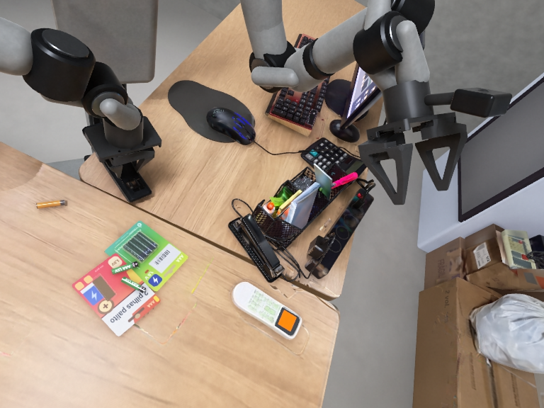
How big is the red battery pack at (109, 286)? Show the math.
Real size ≈ 12.1 cm
Edge pixels: (93, 268), (140, 319)
Apparent size = sqrt((140 - 93)^2 + (319 - 268)^2) = 69 px
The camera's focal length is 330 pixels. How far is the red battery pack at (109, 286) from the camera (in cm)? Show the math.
Depth = focal length * real size / apparent size = 330 * 12.1 / 69 = 57.9 cm
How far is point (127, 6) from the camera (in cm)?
57.2
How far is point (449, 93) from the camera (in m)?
0.373
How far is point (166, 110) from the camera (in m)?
0.808
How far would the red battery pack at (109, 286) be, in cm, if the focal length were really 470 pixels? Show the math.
Depth = focal length * real size / apparent size = 470 * 12.1 / 69 = 82.4 cm
